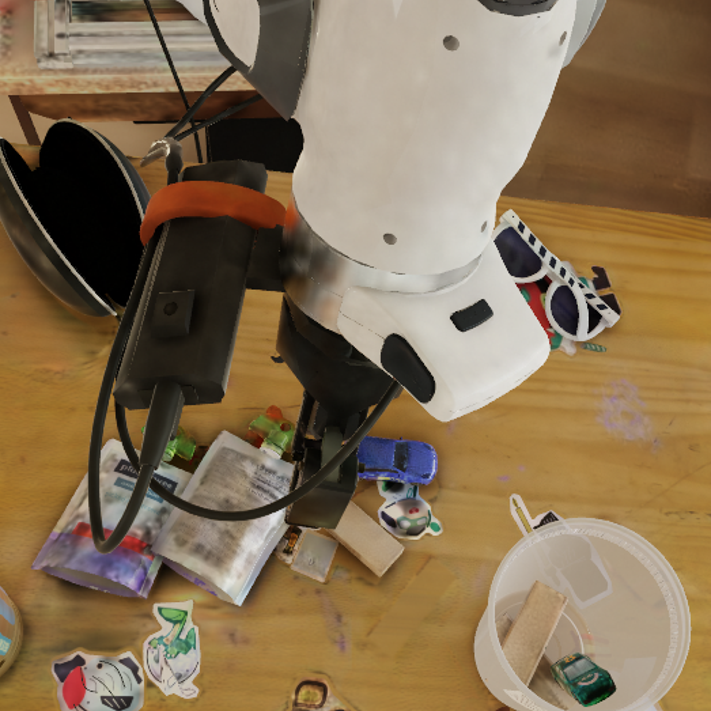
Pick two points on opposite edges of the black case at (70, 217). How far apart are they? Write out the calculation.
Actual size ~ 10.3 cm
Endpoints: (16, 250), (139, 176)
Size in the image = sqrt((139 - 16)**2 + (250 - 176)**2) = 144 px
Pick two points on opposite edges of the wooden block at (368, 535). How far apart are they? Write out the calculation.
Actual size ~ 2.6 cm
Endpoints: (353, 553), (378, 524)
Size in the image = sqrt((378 - 353)**2 + (553 - 524)**2) = 38 px
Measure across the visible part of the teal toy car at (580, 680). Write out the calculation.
Actual size ~ 2.6 cm
Endpoints: (569, 695), (596, 663)
Size in the image = sqrt((596 - 569)**2 + (695 - 663)**2) = 42 px
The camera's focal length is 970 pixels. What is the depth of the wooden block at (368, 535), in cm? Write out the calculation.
Distance = focal length * actual size / size in the image = 970 * 2.6 / 38 = 66.4 cm
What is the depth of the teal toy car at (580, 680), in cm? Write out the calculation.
Distance = focal length * actual size / size in the image = 970 * 2.6 / 42 = 60.0 cm
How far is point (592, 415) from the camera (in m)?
0.749
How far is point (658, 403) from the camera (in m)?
0.759
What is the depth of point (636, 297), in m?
0.791
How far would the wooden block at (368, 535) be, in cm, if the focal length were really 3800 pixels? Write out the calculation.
Distance = focal length * actual size / size in the image = 3800 * 2.6 / 38 = 260.0 cm
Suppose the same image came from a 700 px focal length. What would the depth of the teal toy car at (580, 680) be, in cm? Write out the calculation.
Distance = focal length * actual size / size in the image = 700 * 2.6 / 42 = 43.3 cm
